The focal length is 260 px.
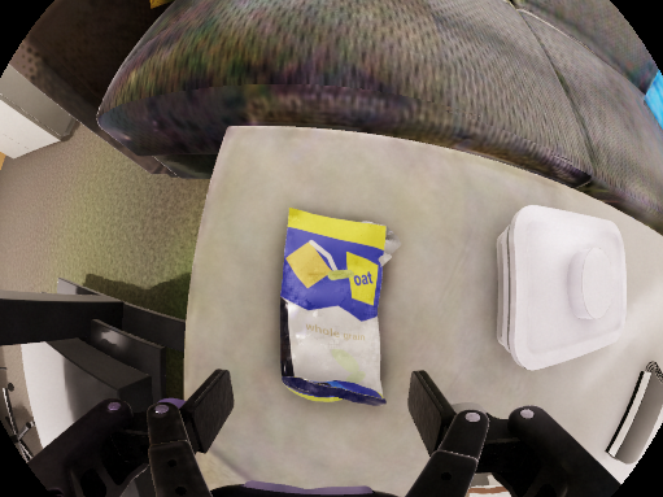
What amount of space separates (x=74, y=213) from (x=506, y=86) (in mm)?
1295

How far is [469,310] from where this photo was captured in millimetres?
153

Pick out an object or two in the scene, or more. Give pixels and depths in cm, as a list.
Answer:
- white container (542, 277): 12.2 cm
- blue yellow wrapper (347, 297): 13.8 cm

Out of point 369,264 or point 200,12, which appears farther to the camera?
point 200,12

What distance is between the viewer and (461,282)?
0.512 feet

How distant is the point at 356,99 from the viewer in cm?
24.0

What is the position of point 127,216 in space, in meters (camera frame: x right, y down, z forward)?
(-0.643, -0.103, 0.631)

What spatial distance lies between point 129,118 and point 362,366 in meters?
0.421

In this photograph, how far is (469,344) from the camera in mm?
149

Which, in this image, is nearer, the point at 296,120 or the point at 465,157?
the point at 465,157

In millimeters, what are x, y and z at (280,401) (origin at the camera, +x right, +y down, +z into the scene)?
(-33, 99, 144)

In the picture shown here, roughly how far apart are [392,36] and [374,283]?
270 mm

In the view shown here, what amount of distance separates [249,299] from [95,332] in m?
0.528

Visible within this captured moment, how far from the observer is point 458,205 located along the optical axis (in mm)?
165

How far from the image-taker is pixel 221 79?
9.06 inches

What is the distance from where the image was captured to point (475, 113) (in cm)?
23.2

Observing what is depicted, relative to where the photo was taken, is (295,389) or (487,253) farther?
(487,253)

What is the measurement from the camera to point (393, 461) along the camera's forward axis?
135 millimetres
